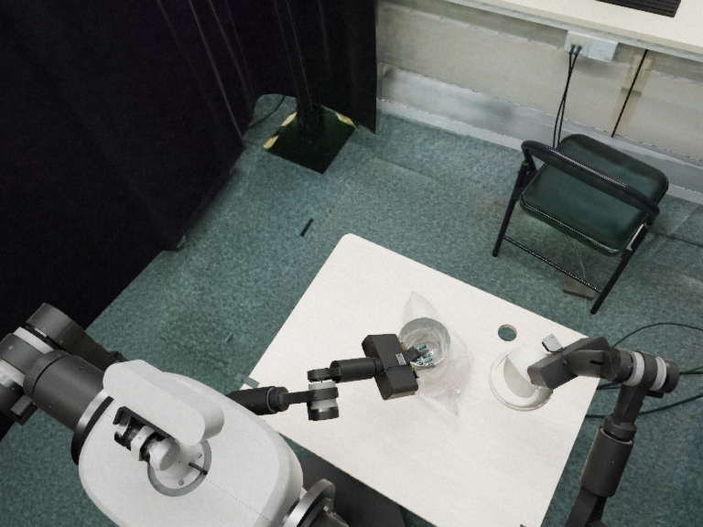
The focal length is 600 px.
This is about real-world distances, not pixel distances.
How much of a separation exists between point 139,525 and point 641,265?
6.965ft

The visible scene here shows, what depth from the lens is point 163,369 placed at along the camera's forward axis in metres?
2.344

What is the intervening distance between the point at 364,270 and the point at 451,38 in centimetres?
120.1

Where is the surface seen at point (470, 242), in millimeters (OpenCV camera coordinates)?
(494, -85, 2477)

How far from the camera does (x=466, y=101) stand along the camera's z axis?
2600 millimetres

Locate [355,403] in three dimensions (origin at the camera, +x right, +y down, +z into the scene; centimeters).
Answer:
(1.1, 35.9, 154.3)

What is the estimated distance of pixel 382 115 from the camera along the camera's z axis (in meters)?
2.880

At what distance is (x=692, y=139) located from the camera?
2.247 m

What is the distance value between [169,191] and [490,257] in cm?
133.5

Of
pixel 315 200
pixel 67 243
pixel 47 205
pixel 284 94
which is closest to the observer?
pixel 47 205

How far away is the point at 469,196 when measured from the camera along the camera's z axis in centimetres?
259.3

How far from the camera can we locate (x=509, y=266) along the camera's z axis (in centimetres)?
240.3

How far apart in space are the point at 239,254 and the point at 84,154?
75.6cm

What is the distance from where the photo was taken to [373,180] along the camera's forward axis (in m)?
2.691

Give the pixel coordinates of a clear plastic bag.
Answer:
(457,367)

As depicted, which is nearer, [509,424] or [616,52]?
[509,424]

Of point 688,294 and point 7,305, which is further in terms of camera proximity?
point 688,294

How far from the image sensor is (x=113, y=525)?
2072 millimetres
